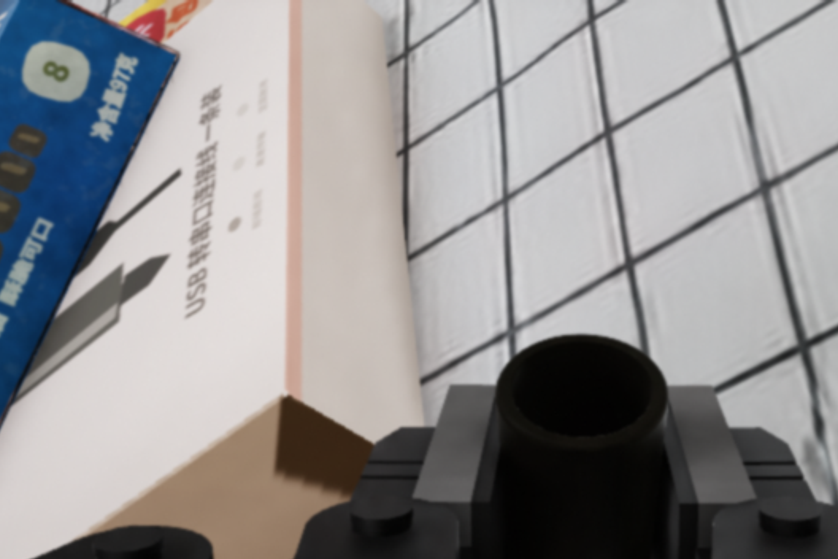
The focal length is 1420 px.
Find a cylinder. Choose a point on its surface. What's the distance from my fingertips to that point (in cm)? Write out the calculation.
Where the fingertips would meet: pixel (581, 494), depth ≈ 15.0 cm
Cylinder: pixel (567, 440), depth ≈ 12.5 cm
Ahead = object depth - fingertip depth = 12.5 - 15.0 = -2.5 cm
Right of the fingertips ≈ -0.1 cm
Down from the fingertips ≈ -0.7 cm
Straight-line distance = √(ahead² + right² + down²) = √((-2.5)² + (-0.1)² + (-0.7)²) = 2.6 cm
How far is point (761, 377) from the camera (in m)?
0.298
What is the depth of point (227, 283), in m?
0.366
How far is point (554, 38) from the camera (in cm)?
41.5
